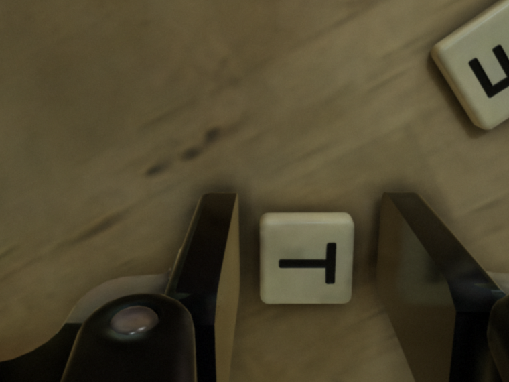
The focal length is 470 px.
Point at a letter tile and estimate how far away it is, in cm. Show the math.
Position in the image: (313, 250)
Endpoints: (260, 258), (352, 258)
Size in pixels = 352 − 260 = 92 px
Actual size ≈ 1.9 cm
Distance from the camera = focal length × actual size / size in pixels = 470 × 1.9 / 92 = 9.7 cm
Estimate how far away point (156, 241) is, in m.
0.099
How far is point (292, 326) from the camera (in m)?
0.104
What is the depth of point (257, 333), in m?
0.104
